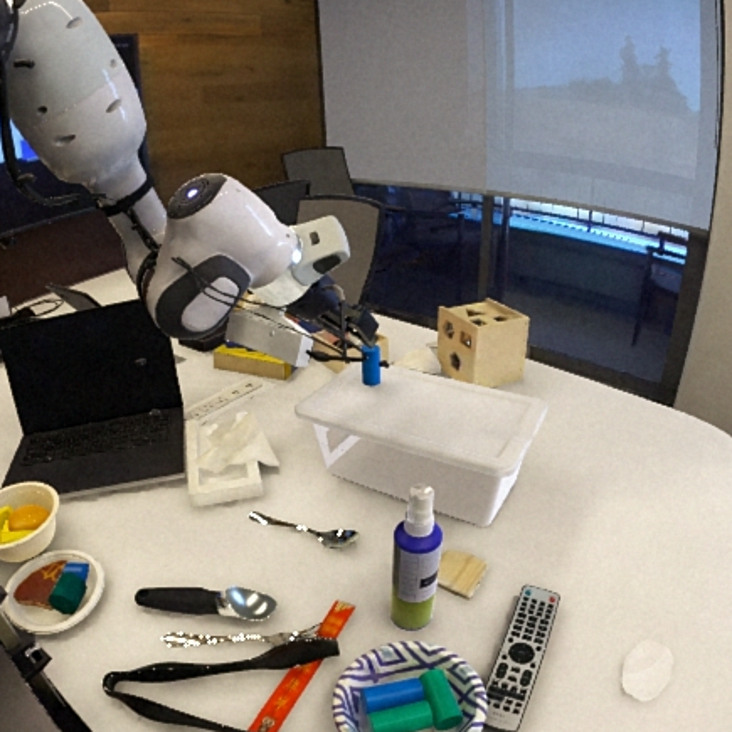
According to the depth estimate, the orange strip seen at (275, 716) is 18.4 in from the camera.
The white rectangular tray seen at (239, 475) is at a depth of 32.9 in.
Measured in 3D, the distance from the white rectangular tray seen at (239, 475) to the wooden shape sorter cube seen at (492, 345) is 21.5 in.
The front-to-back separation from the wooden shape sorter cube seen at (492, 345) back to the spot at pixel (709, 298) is 27.8 in.
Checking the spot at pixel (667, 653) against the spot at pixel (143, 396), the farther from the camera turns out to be the spot at pixel (143, 396).
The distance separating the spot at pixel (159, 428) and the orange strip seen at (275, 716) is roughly 24.1 in.
